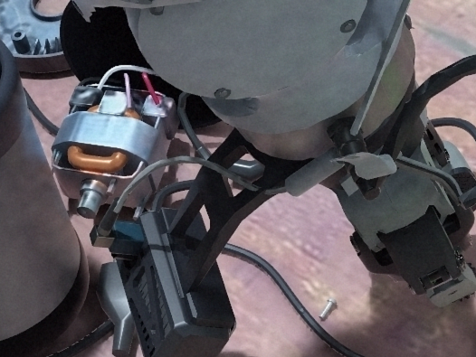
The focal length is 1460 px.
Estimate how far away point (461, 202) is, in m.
0.546
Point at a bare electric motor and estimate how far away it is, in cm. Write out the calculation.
Pixel: (87, 142)
Edges: (55, 175), (159, 92)
Apparent size = sqrt((159 - 55)^2 + (175 - 92)^2) = 133 px
Actual size: about 6.9 cm
Depth = focal length * actual size / apparent size = 1460 * 6.9 / 133 = 75.7 cm
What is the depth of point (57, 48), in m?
0.794
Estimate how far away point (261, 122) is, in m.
0.512
